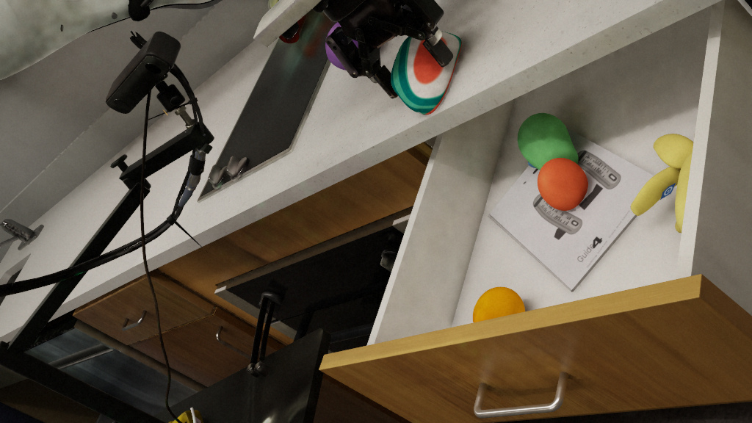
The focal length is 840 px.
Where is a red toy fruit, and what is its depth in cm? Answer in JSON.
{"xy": [561, 189], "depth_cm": 88.9}
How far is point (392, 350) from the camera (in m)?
0.805
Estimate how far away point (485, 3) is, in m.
0.996
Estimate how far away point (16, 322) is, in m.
2.273
